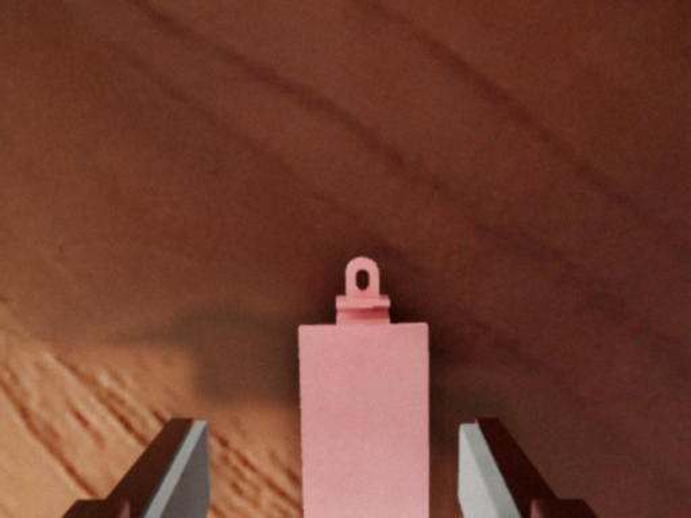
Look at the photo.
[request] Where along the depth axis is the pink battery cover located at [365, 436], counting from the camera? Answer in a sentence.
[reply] In this image, the depth of the pink battery cover located at [365, 436] is roughly 161 mm.
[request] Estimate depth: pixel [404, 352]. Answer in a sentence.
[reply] Measured from the camera, pixel [404, 352] is 158 mm away.
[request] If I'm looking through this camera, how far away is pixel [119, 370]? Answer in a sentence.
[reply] From where the picture was taken, pixel [119, 370] is about 166 mm away.
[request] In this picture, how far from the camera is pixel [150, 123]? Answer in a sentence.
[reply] Pixel [150, 123] is at a depth of 164 mm.
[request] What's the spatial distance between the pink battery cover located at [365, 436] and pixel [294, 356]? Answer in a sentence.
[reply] Taking depth into account, the pink battery cover located at [365, 436] and pixel [294, 356] are 21 mm apart.
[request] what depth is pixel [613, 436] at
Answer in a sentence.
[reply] Pixel [613, 436] sits 166 mm from the camera.
